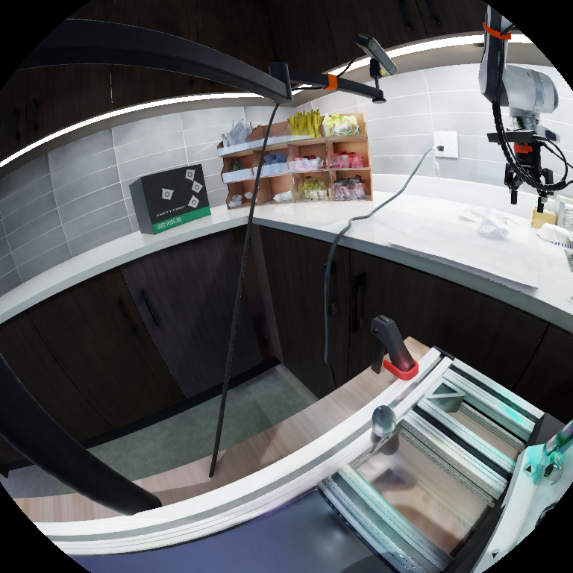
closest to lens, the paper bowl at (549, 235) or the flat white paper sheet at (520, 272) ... the flat white paper sheet
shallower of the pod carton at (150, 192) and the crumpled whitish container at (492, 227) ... the crumpled whitish container
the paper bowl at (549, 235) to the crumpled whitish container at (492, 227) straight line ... 0.225 m
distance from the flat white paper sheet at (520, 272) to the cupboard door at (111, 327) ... 1.158 m
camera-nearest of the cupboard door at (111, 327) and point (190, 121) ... the cupboard door at (111, 327)
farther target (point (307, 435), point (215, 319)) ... point (215, 319)
